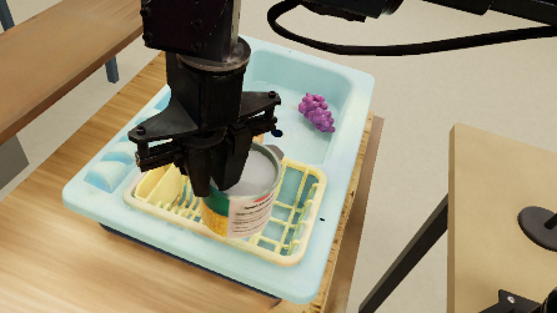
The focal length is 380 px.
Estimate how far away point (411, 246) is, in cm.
91.3
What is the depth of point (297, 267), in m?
0.344
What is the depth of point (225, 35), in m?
0.185
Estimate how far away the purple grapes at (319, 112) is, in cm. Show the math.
Real size ≈ 3.4 cm
Opposite edges: (310, 122), (327, 104)
Size in pixels = √((327 - 310)² + (122 - 104)²) = 25 px
Depth = focal length · real size / size in pixels = 380 · 3.4 / 25 = 51.7 cm
